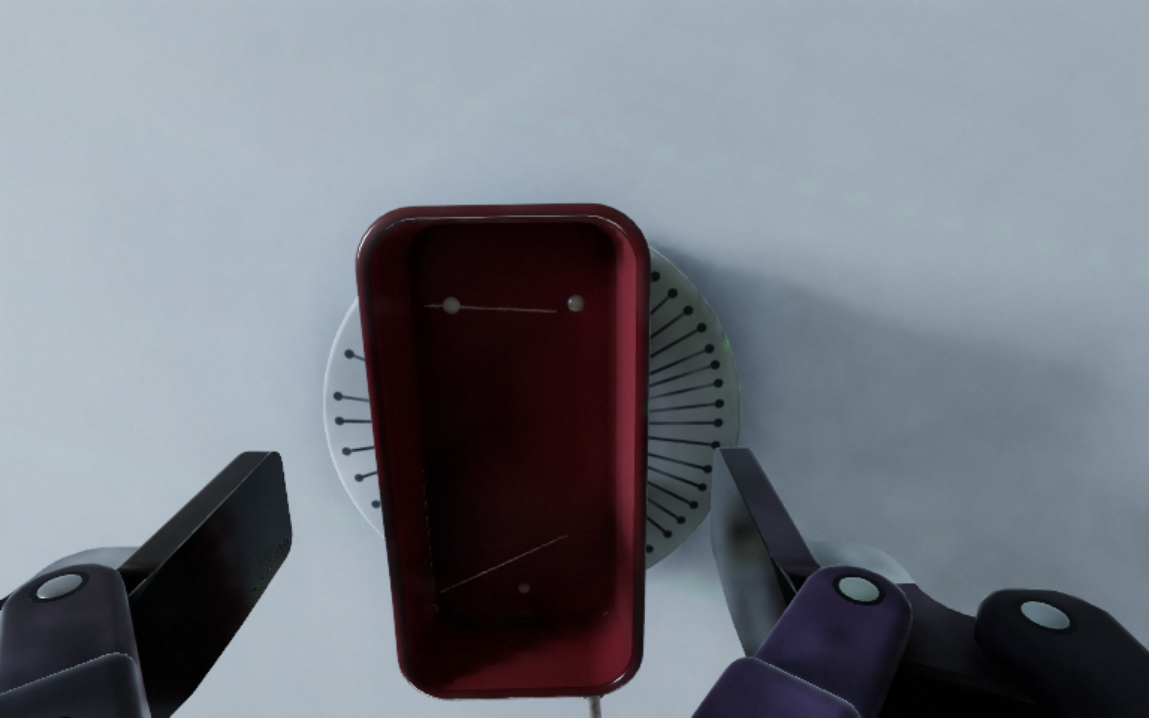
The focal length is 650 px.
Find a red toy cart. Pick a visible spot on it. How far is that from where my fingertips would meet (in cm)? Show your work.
Where the fingertips would meet: pixel (506, 469), depth ≈ 13.4 cm
Red toy cart: pixel (533, 403), depth ≈ 13.6 cm
Ahead = object depth − fingertip depth = 13.6 − 13.4 = 0.2 cm
Right of the fingertips ≈ 0.5 cm
Down from the fingertips ≈ -1.3 cm
Total distance = √(ahead² + right² + down²) = √(0.2² + 0.5² + (-1.3)²) = 1.4 cm
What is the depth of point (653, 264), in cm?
15.0
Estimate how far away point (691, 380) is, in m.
0.159
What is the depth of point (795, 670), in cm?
6.5
